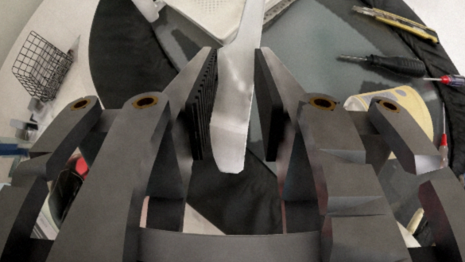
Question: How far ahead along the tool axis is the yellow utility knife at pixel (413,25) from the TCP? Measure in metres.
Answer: About 0.128 m along the axis.

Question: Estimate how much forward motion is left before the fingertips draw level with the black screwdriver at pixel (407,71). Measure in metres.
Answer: Looks like 0.079 m.

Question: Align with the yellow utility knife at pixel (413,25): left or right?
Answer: Confirmed: right.

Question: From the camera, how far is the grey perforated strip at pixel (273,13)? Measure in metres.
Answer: Estimated at 0.197 m.

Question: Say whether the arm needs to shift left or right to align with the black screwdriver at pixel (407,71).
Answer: Confirmed: right.

